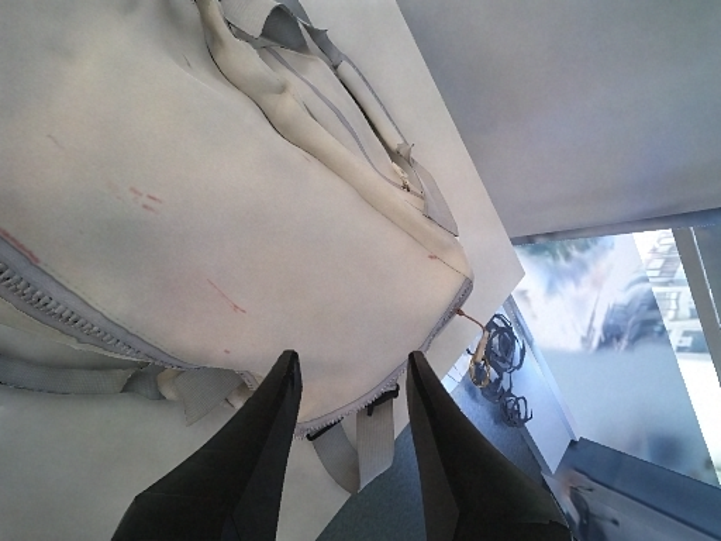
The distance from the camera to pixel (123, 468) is 28.0 centimetres.
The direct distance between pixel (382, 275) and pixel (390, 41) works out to 36.5 centimetres.
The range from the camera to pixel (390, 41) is 44.0 centimetres.
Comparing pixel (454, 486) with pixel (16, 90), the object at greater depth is pixel (16, 90).
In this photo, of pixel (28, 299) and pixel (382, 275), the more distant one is pixel (382, 275).
